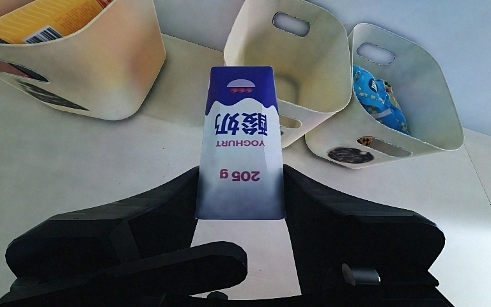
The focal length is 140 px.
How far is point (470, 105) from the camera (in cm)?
39.1
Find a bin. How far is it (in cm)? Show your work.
Pixel: (107, 77)
Edges: (74, 32), (107, 120)
Size in pixels = sqrt((107 - 74)**2 + (120 - 32)**2) = 94 px
Physical size ~ 13.4 cm
Distance from the camera = focal length * physical size / size in pixels = 140 * 13.4 / 94 = 20.0 cm
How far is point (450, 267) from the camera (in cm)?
28.5
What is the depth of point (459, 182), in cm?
37.1
